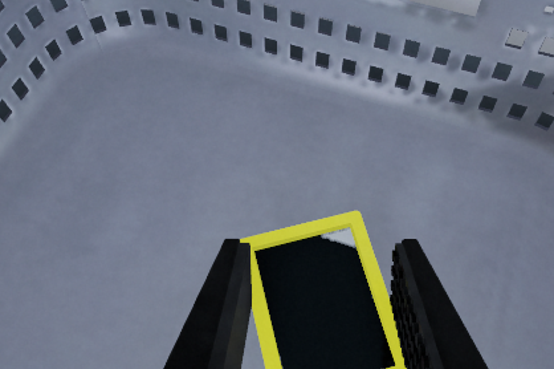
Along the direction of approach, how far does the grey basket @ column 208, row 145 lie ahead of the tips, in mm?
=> 87
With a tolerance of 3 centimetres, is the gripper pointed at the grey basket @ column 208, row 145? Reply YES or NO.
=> NO
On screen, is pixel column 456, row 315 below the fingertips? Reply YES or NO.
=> YES
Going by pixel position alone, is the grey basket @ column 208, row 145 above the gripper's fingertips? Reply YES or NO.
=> YES
